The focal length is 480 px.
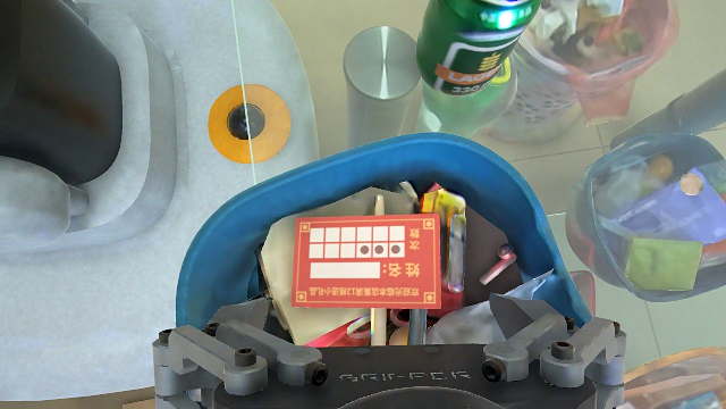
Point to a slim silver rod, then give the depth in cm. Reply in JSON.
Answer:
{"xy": [420, 339], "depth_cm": 26.8}

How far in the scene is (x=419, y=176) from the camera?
31.8cm

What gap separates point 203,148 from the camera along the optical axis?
0.54m

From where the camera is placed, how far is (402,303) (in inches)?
10.76

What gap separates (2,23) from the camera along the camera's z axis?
32.3 cm

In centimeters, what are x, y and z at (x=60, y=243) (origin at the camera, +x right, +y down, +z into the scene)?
(-30.3, 3.9, 48.0)

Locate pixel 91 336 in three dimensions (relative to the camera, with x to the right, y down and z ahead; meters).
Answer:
(-0.284, 0.138, 0.501)

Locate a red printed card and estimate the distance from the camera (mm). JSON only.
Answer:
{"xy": [342, 269], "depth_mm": 286}

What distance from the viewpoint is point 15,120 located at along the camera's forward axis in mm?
331

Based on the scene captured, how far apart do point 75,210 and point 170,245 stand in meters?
0.11

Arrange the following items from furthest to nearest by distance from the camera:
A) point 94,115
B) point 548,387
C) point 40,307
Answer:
point 40,307 → point 94,115 → point 548,387

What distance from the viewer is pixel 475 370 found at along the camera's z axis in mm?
124

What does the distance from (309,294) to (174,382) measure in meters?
0.14

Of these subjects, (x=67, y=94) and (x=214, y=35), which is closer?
(x=67, y=94)

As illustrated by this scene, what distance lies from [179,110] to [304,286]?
34.0cm

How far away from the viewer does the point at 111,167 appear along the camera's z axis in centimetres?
45.5

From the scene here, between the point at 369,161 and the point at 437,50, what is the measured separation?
3.88 inches

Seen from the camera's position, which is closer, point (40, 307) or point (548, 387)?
point (548, 387)

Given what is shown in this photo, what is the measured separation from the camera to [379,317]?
0.28 meters
